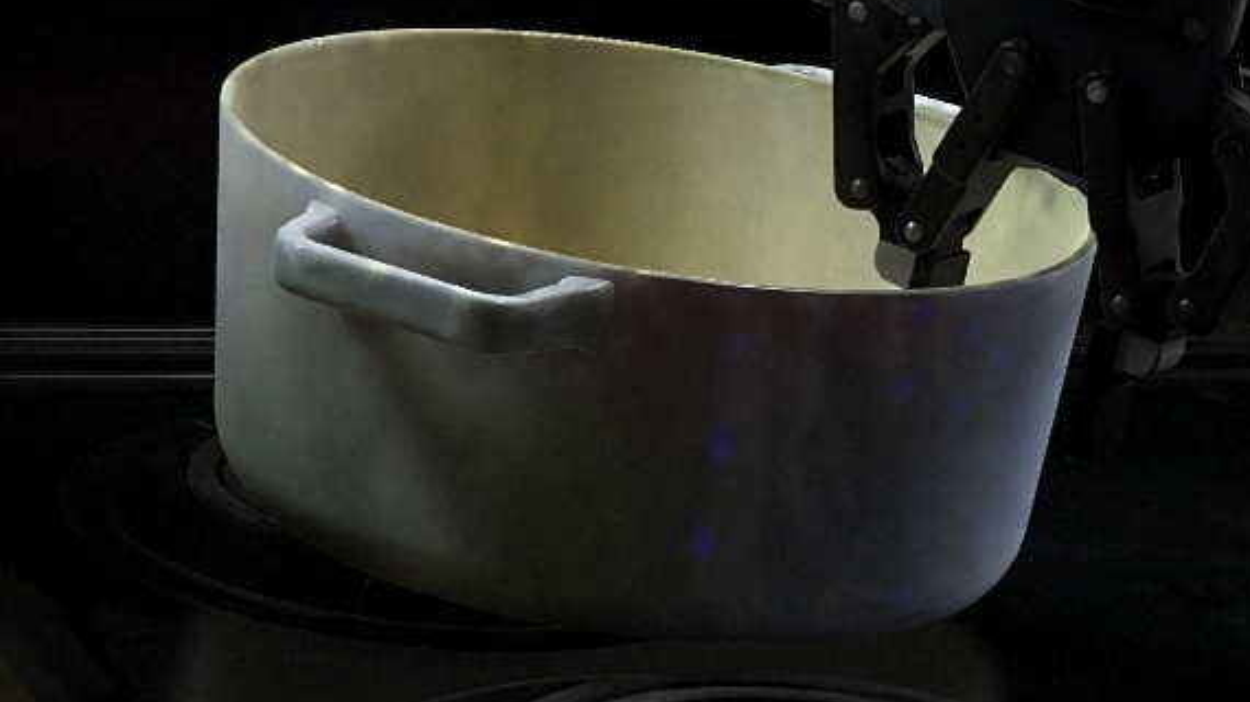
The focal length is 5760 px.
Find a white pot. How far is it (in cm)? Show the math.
Pixel: (551, 426)
Edge pixels: (217, 282), (1059, 398)
Apparent size = √((1059 - 217)² + (398 - 282)²) = 850 px
Physical size ≈ 22.8 cm
Distance = focal length · physical size / apparent size = 5760 · 22.8 / 850 = 154.5 cm
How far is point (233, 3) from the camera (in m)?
1.74
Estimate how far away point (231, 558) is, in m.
1.65
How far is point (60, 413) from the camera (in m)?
1.68
